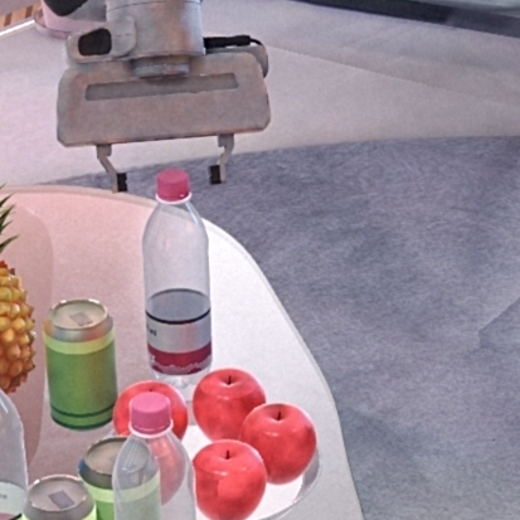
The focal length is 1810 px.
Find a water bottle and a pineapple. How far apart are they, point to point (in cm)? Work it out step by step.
Water bottle: pixel (184, 325), depth: about 173.4 cm
Pineapple: pixel (11, 346), depth: about 173.6 cm
Gap in the image plane: about 16.6 cm
Depth gap = 173.6 - 173.4 = 0.2 cm
Distance = sqrt(gap in the image plane^2 + depth gap^2) = sqrt(16.6^2 + 0.2^2) = 16.6 cm
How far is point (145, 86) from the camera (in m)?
1.681
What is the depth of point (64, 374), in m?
1.685
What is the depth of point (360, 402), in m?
2.463
